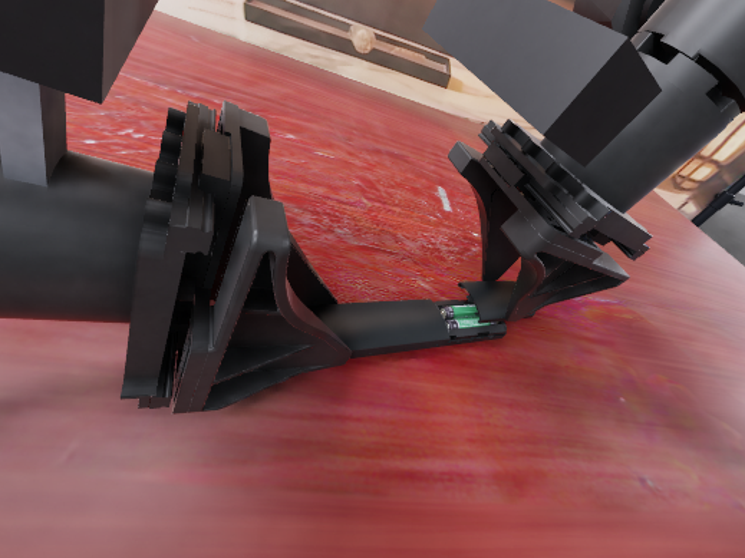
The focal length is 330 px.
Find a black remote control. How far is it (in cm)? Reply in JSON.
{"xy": [375, 322], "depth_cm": 21.1}
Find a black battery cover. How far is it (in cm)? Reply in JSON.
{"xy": [494, 309], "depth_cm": 24.3}
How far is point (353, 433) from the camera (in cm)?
17.2
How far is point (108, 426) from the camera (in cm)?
14.2
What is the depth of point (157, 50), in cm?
43.8
